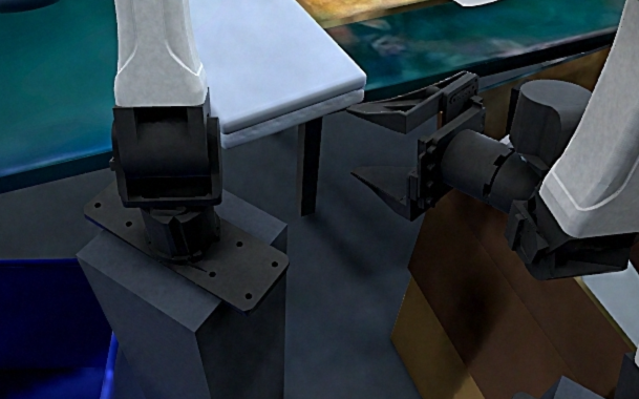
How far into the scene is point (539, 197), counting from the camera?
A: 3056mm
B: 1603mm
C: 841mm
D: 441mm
D
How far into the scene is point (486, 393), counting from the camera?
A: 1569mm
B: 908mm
B
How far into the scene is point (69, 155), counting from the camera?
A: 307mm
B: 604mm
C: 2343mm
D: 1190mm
B
